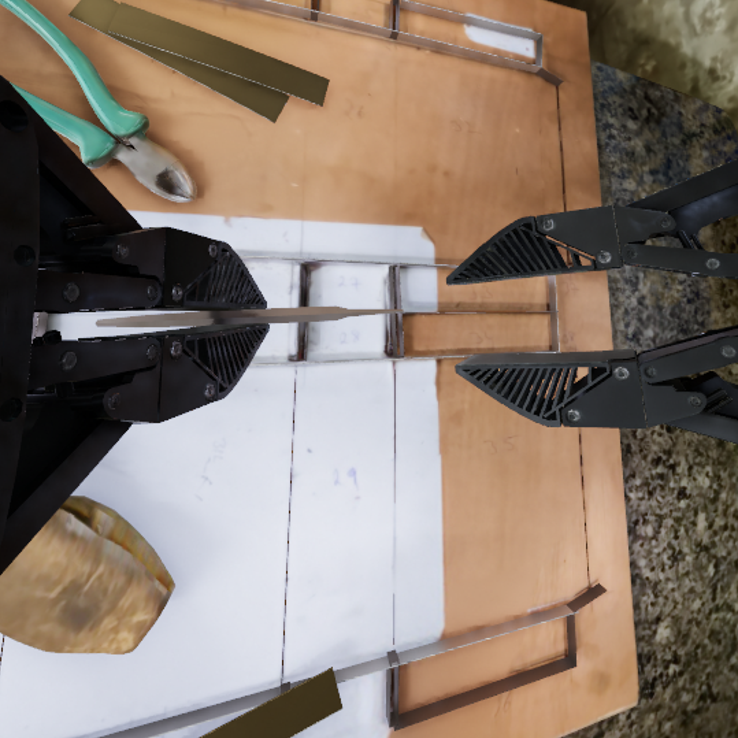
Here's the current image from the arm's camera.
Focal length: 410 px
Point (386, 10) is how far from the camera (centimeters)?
It's roughly 25.8cm from the lens.
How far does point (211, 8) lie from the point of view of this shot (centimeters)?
Its depth is about 24.0cm.
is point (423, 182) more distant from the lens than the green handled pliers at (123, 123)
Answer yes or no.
yes
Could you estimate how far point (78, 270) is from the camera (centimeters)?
12.1cm, roughly.
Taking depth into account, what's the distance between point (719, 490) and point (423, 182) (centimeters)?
They're about 40.2cm apart.
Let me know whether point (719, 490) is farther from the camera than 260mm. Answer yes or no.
yes
